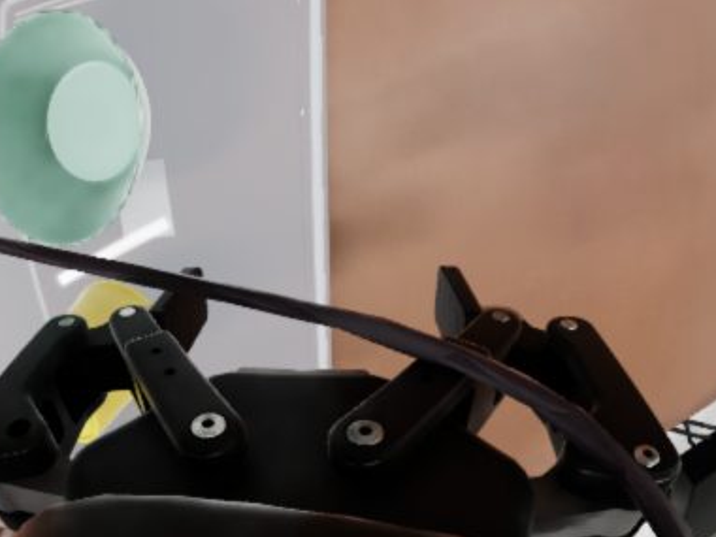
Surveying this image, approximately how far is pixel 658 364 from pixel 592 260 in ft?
0.471

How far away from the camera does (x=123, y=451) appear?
61 mm

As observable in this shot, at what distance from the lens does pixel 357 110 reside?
0.206 metres

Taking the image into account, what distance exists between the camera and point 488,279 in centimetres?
24.8

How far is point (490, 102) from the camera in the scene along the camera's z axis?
0.205 metres

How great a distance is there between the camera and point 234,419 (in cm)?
6.4

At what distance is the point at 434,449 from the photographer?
6.7 centimetres

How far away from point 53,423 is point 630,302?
33.0 centimetres

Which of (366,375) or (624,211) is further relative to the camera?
(624,211)

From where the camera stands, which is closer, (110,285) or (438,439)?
(438,439)

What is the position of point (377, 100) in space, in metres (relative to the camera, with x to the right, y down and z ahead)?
(0.011, -0.088, 0.205)

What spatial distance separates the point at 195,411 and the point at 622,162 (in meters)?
0.264

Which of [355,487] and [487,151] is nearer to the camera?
[355,487]

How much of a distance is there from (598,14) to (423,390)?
240mm

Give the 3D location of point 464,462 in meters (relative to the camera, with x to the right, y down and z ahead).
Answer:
(0.018, 0.033, 0.063)

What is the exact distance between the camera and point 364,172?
22.0 cm

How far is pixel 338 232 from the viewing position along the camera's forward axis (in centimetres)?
23.4

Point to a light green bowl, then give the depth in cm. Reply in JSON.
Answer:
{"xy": [25, 146], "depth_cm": 18.3}
